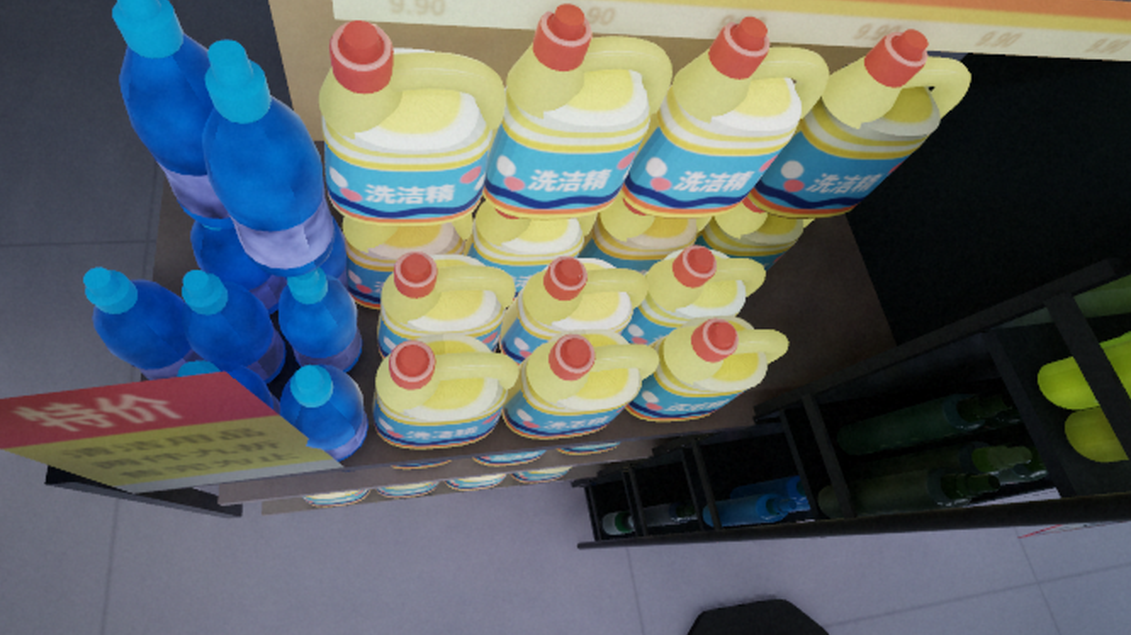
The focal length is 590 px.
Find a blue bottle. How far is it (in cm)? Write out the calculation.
Location: (311, 337)
Opposite edges: (283, 336), (356, 311)
Span in the image = sqrt((356 - 283)**2 + (336 - 311)**2) = 77 px
True span ~ 7.6 cm
Distance = focal length * true span / span in the image = 590 * 7.6 / 77 = 58.2 cm
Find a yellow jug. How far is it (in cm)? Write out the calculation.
Location: (401, 118)
Opposite edges: (321, 110), (487, 155)
Span in the image = sqrt((487 - 321)**2 + (155 - 110)**2) = 172 px
True span ~ 13.4 cm
Distance = focal length * true span / span in the image = 590 * 13.4 / 172 = 46.0 cm
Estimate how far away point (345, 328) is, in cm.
60.7
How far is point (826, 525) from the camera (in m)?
0.660
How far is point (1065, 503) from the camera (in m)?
0.426
